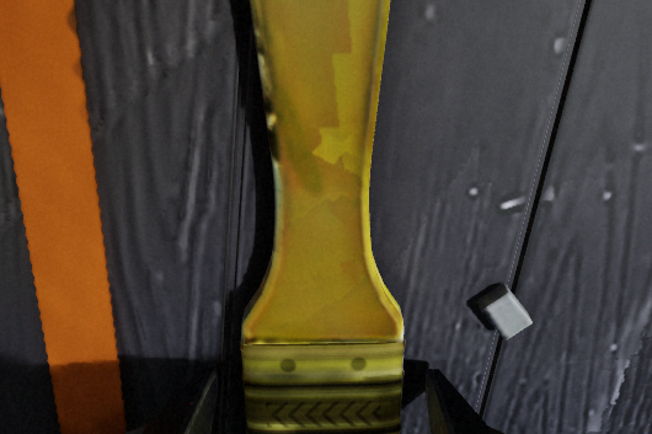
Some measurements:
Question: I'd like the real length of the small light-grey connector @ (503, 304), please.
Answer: about 11 millimetres

